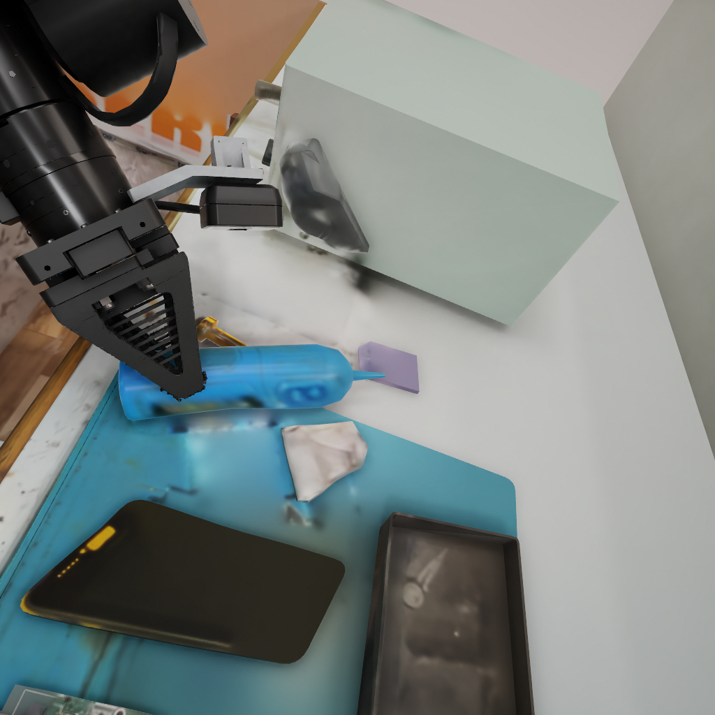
From where the picture was taken, the flat purple block @ (x=405, y=377) is about 0.378 m away.
The camera sees the crumpled cloth @ (x=332, y=456) at a depth of 0.317 m.
Of the black phone screen @ (x=145, y=583) and point (x=330, y=479), the one in front from the camera's view is the black phone screen @ (x=145, y=583).
Between point (x=89, y=690) and the blue cylinder @ (x=255, y=376), the nearer to the camera turns out to be point (x=89, y=690).
Out of point (x=310, y=625) and point (x=329, y=248), the one further from the camera is point (x=329, y=248).
Point (x=237, y=403) is at a depth of 0.309 m.
The 3D distance between the blue cylinder @ (x=255, y=376) and the crumpled cloth @ (x=332, y=456) comes to 0.070 m.
From the look of it, point (x=395, y=662) is 0.262 m from the camera.
